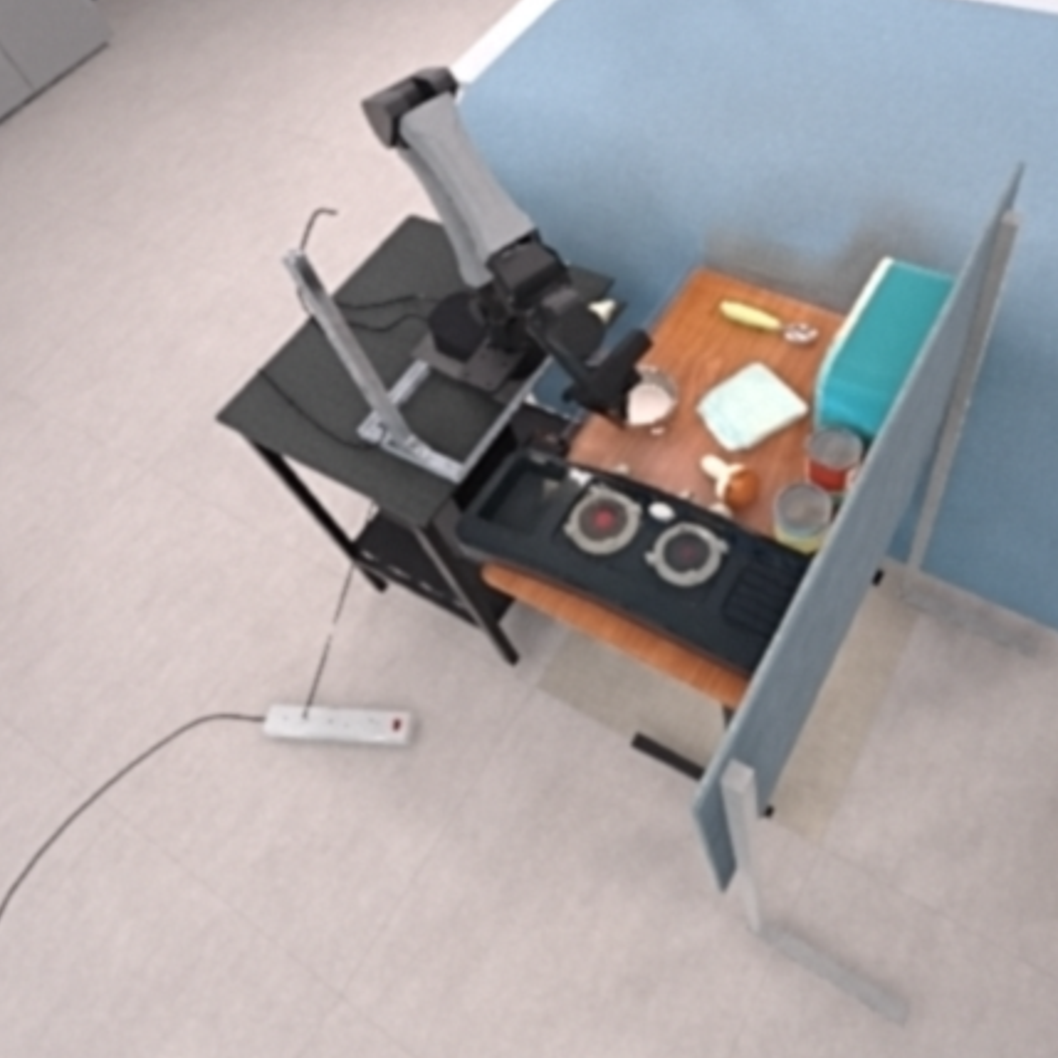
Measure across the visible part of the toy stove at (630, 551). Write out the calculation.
Real size ~ 16.5 cm
Opposite edges: (604, 610), (659, 487)
Size in the image = sqrt((659 - 604)**2 + (610 - 487)**2) = 135 px
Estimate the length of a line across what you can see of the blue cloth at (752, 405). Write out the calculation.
Real size ~ 11.9 cm
Opposite edges: (712, 431), (784, 385)
Size in the image = sqrt((784 - 712)**2 + (431 - 385)**2) = 85 px
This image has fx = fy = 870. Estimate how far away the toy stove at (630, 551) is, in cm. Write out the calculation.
Depth = focal length * real size / size in the image = 870 * 16.5 / 135 = 106.3 cm
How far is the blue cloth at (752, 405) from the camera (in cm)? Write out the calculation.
Depth = focal length * real size / size in the image = 870 * 11.9 / 85 = 121.8 cm
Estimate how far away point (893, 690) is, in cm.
161.7
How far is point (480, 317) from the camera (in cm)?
120.2
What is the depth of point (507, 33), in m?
1.620
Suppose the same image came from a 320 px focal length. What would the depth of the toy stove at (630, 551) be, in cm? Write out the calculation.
Depth = focal length * real size / size in the image = 320 * 16.5 / 135 = 39.1 cm
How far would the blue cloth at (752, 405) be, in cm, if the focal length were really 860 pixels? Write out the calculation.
Depth = focal length * real size / size in the image = 860 * 11.9 / 85 = 120.4 cm
